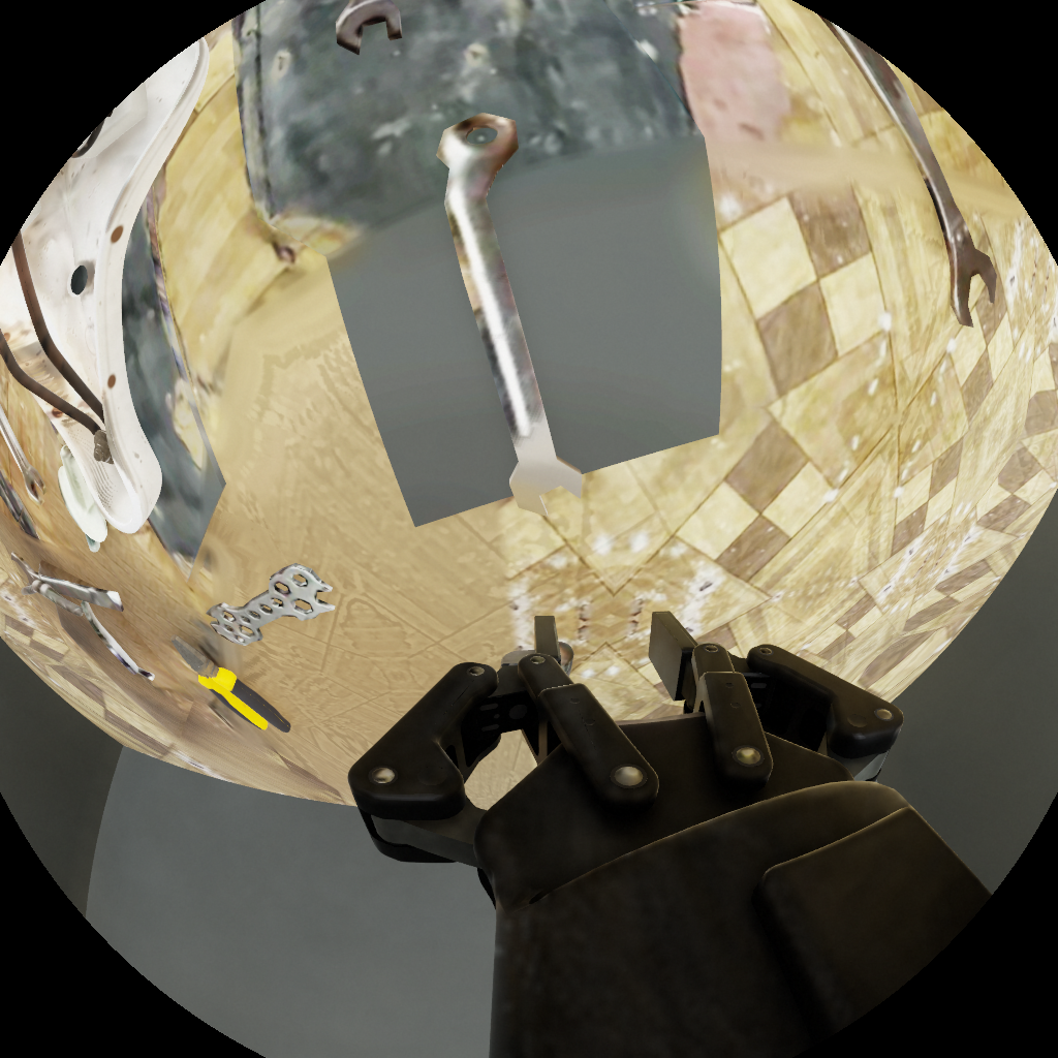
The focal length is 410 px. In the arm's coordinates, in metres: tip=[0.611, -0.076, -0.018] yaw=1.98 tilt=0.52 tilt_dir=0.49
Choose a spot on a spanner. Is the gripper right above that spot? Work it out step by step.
Spanner: pixel (537, 442)
Where the gripper would land: (578, 527)
Error right in the image ~ -0.024 m
Error up in the image ~ 0.056 m
Image right, in the arm's axes = (cos(yaw), sin(yaw)) = (cos(1.98), sin(1.98)) = (-0.398, 0.917)
Image up, in the arm's axes = (-sin(yaw), cos(yaw)) = (-0.917, -0.398)
Move = error right * image right + error up * image up = -0.024 * (-0.398, 0.917) + 0.056 * (-0.917, -0.398) = (-0.042, -0.044) m
New position = tip + move = (0.611, -0.076) + (-0.042, -0.044) = (0.569, -0.120) m
Length of the move = sqrt((-0.042)**2 + (-0.044)**2) = 0.061 m
Lined up (within 0.02 m)? 0.061 >= 0.02, so no
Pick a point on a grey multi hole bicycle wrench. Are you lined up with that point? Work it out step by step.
Grey multi hole bicycle wrench: pixel (273, 614)
Where the gripper would land: (578, 527)
Error right in the image ~ -0.215 m
Error up in the image ~ -0.067 m
Image right, in the arm's axes = (cos(yaw), sin(yaw)) = (cos(1.98), sin(1.98)) = (-0.398, 0.917)
Image up, in the arm's axes = (-sin(yaw), cos(yaw)) = (-0.917, -0.398)
Move = error right * image right + error up * image up = -0.215 * (-0.398, 0.917) + (-0.067) * (-0.917, -0.398) = (0.147, -0.170) m
New position = tip + move = (0.611, -0.076) + (0.147, -0.170) = (0.758, -0.246) m
Length of the move = sqrt(0.147**2 + (-0.170)**2) = 0.225 m
Lined up (within 0.02 m)? 0.225 >= 0.02, so no
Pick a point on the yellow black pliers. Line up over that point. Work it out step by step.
Yellow black pliers: pixel (221, 688)
Where the gripper would land: (578, 527)
Error right in the image ~ -0.358 m
Error up in the image ~ -0.195 m
Image right, in the arm's axes = (cos(yaw), sin(yaw)) = (cos(1.98), sin(1.98)) = (-0.398, 0.917)
Image up, in the arm's axes = (-sin(yaw), cos(yaw)) = (-0.917, -0.398)
Move = error right * image right + error up * image up = -0.358 * (-0.398, 0.917) + (-0.195) * (-0.917, -0.398) = (0.321, -0.251) m
New position = tip + move = (0.611, -0.076) + (0.321, -0.251) = (0.932, -0.327) m
Length of the move = sqrt(0.321**2 + (-0.251)**2) = 0.407 m
Lined up before moving (within 0.02 m)? 0.407 >= 0.02, so no
